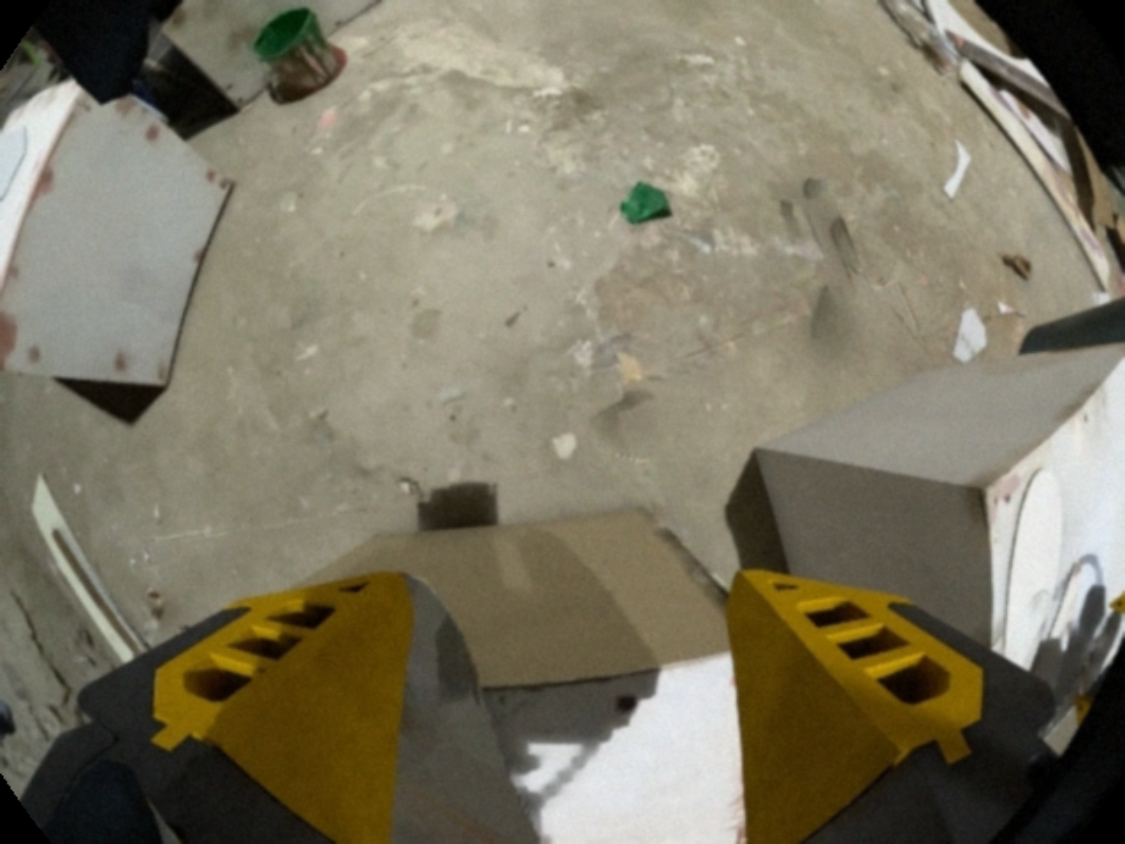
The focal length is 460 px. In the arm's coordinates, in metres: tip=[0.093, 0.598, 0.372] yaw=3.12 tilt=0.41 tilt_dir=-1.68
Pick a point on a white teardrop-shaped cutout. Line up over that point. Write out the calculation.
White teardrop-shaped cutout: pixel (1022, 600)
Spot straight below the gripper: (562, 452)
Offset right in the image ≈ 0.267 m
Offset up in the image ≈ -0.072 m
Image right, in the arm's axes = (cos(yaw), sin(yaw)) = (cos(3.12), sin(3.12)) = (-1.000, 0.022)
Image up, in the arm's axes = (-sin(yaw), cos(yaw)) = (-0.022, -1.000)
Move = offset right * image right + offset up * image up = 0.267 * (-1.000, 0.022) + (-0.072) * (-0.022, -1.000) = (-0.265, 0.078) m
New position = tip + move = (0.093, 0.598) + (-0.265, 0.078) = (-0.172, 0.676) m
Length of the move = sqrt((-0.265)^2 + 0.078^2) = 0.276 m
Lined up before the move (within 0.02 m)? 0.276 >= 0.02, so no
